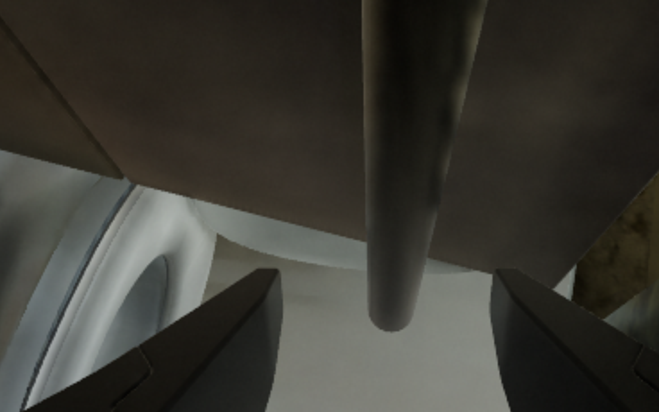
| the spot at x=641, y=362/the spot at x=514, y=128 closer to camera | The spot at x=641, y=362. |
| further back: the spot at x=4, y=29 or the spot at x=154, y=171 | The spot at x=154, y=171. |
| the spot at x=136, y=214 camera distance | 800 millimetres. |
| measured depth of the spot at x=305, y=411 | 1302 millimetres. |
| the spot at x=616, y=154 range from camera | 115 millimetres. |
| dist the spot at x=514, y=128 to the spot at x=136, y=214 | 731 millimetres. |
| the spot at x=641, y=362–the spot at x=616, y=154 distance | 49 millimetres. |
